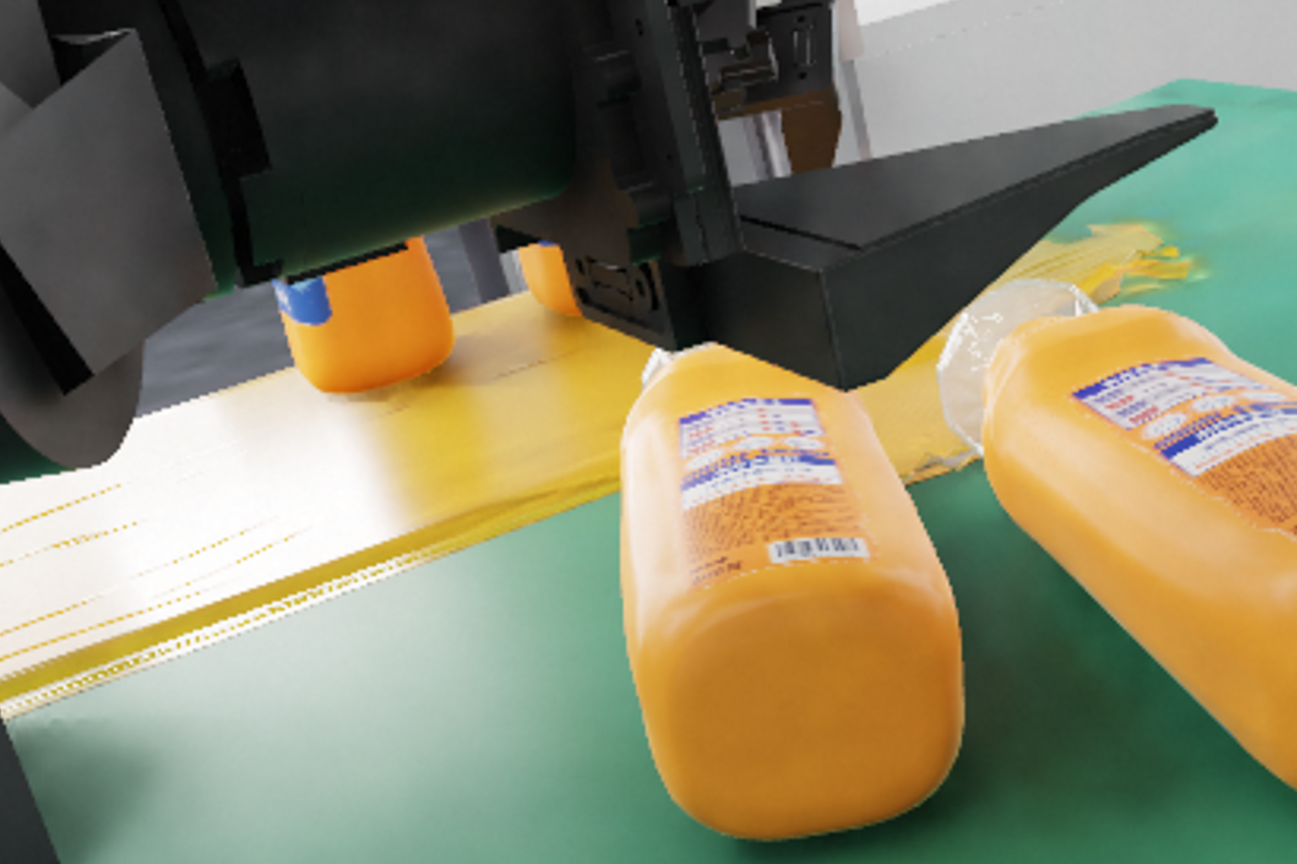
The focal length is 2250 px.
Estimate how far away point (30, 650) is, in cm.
79.9
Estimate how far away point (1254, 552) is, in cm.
51.4
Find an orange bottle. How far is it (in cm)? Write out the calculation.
Pixel: (786, 710)
Edge pixels: (623, 613), (939, 561)
Size in pixels = √((939 - 623)² + (613 - 561)²) = 320 px
Actual size ≈ 8.1 cm
Depth = focal length × actual size / size in pixels = 2250 × 8.1 / 320 = 57.0 cm
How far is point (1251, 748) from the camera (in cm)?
53.2
